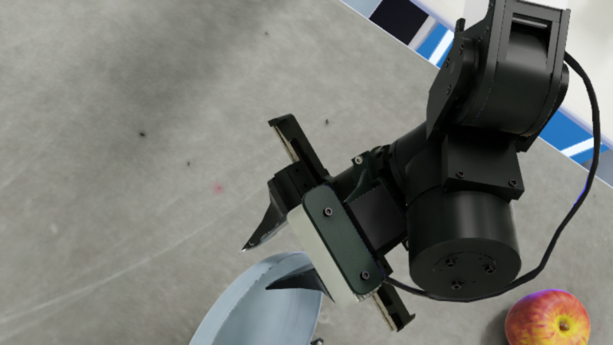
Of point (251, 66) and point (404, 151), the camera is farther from point (251, 66).
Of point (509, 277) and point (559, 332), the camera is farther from point (559, 332).
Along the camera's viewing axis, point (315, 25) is 859 millimetres out.
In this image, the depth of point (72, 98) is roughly 779 millimetres.
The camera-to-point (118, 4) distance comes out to 816 millimetres.
